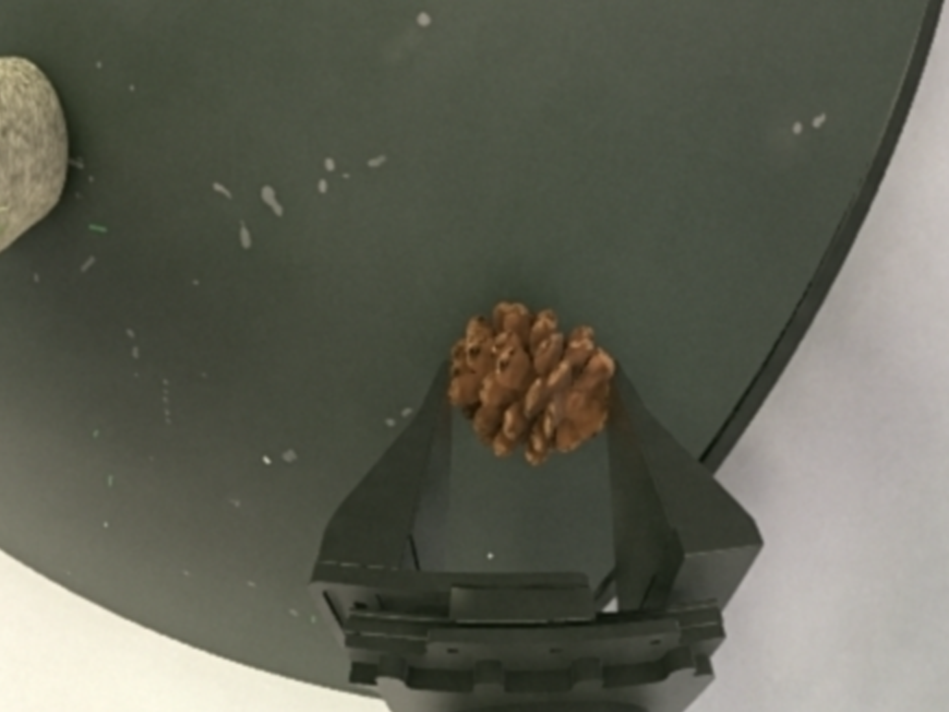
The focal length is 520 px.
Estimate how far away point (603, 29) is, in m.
0.149
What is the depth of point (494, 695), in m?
0.085
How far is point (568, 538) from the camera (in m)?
0.264
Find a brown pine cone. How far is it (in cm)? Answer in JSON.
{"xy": [529, 400], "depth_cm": 13.9}
